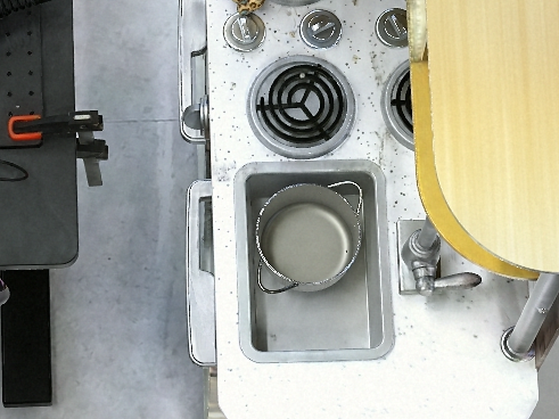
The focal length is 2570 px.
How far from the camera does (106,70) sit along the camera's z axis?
3792 mm

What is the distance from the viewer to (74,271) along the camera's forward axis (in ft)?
12.135

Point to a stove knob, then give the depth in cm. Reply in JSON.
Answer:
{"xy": [247, 33], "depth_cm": 318.9}

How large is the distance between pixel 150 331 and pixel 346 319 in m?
0.571

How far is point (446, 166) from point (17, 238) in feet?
1.799

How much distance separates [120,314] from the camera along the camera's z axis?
3.682m

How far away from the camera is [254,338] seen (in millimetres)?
3133

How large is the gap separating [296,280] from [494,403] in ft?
0.972

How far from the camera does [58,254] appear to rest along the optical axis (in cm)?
297.2

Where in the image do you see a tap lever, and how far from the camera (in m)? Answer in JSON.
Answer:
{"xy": [470, 281], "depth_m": 3.061}

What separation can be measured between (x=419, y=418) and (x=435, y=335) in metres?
0.105

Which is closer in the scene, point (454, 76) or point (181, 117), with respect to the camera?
point (454, 76)

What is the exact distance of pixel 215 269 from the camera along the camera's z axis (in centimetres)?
311.7

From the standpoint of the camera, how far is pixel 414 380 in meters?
3.085

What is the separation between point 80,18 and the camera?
3815 millimetres

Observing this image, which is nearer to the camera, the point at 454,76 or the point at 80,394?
the point at 454,76

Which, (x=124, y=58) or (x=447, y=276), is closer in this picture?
(x=447, y=276)

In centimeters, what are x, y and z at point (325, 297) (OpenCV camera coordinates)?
(5.6, 10.9, 318.0)

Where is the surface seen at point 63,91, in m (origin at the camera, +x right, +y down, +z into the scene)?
(-0.255, -0.139, 3.031)

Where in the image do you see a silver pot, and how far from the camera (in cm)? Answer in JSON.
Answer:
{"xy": [313, 240], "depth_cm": 320.0}
